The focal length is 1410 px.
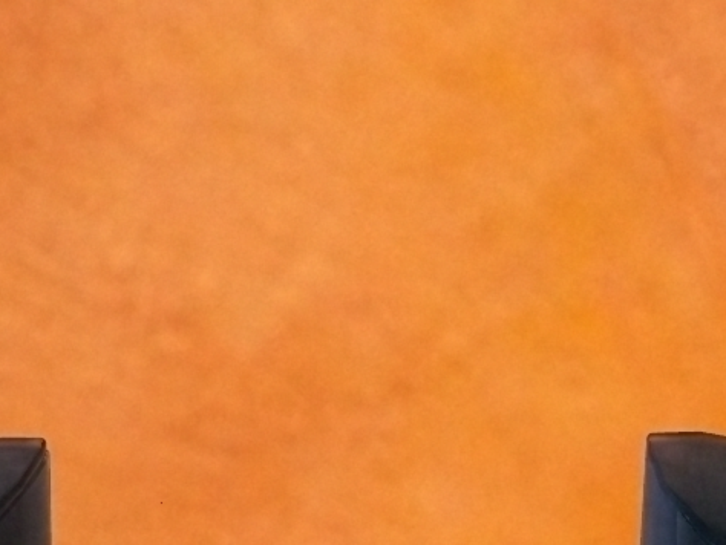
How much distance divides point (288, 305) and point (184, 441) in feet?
0.09

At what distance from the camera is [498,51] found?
0.691ft

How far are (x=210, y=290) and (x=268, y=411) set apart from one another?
0.02m

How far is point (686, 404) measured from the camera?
21.6cm

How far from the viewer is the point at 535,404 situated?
0.713ft

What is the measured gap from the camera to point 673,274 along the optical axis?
214 mm

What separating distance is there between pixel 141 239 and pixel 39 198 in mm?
17

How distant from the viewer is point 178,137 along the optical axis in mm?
215

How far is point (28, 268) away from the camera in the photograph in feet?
0.72

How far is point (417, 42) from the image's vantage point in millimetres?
211

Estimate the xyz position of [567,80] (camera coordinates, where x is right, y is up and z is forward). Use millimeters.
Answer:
(30, 29, 211)

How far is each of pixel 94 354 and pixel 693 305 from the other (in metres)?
0.09

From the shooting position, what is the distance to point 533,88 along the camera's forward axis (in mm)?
211

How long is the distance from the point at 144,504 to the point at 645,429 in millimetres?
79

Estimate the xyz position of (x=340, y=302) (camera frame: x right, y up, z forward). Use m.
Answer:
(-0.003, -0.005, 0.217)

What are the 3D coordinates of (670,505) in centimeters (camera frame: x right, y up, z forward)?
(2.4, -1.8, 11.1)

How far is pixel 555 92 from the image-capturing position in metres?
0.21

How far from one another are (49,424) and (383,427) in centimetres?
5.3
